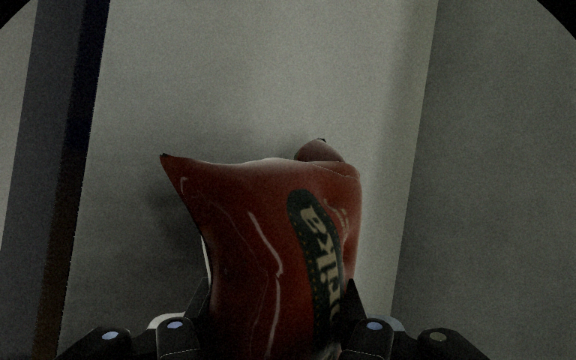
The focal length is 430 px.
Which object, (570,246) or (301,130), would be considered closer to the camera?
(301,130)

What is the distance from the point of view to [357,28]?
1.053ft

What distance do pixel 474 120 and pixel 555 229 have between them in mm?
117

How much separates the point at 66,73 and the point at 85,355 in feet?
0.41

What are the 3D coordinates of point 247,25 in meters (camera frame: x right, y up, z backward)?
(-0.022, 0.083, -0.233)

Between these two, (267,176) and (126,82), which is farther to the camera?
(126,82)

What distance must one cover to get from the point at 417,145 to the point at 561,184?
0.13 metres

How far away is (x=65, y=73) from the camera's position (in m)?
0.19

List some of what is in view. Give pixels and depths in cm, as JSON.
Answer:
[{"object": "red chip bag", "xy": [308, 224], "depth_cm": 15.4}]

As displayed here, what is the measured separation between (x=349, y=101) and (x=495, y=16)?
0.19m

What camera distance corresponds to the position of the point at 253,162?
0.16m

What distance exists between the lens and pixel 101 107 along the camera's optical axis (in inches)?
6.89

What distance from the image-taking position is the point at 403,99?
1.311 ft

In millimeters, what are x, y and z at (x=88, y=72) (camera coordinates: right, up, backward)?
(-81, 44, -177)

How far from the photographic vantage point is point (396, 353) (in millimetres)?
132

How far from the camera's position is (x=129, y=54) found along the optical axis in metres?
0.18

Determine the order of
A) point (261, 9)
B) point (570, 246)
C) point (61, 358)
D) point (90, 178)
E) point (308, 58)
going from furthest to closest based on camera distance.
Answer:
point (570, 246), point (308, 58), point (261, 9), point (90, 178), point (61, 358)

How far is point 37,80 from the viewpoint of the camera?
0.685 ft
